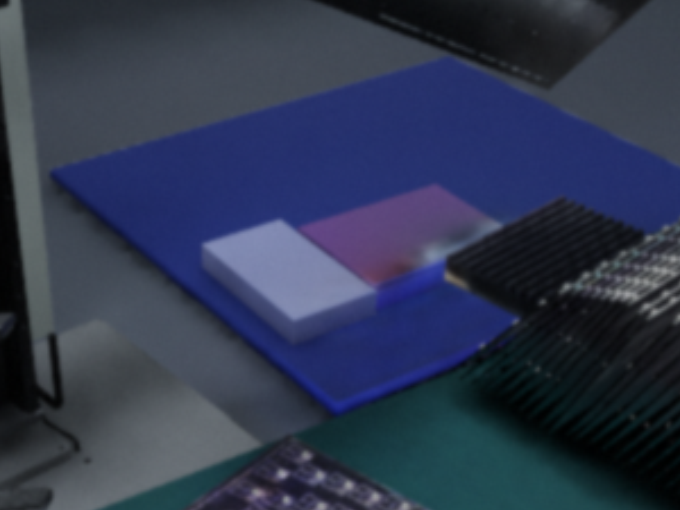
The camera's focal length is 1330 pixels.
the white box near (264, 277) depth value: 2.31 m
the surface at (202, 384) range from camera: 2.19 m
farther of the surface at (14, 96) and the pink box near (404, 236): the pink box near (404, 236)
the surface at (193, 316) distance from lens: 2.36 m
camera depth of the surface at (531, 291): 0.97 m
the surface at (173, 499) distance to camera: 0.80 m
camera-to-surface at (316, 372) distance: 2.16 m
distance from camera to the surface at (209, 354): 2.26 m
